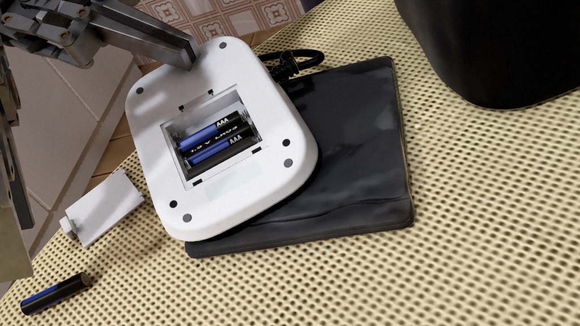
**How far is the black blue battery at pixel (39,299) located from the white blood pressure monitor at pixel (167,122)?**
13.6 centimetres

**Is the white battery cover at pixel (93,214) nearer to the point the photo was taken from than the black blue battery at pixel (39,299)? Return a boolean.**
false

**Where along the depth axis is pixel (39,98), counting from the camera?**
176.8 centimetres

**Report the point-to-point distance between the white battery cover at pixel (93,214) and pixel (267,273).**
16.1 centimetres

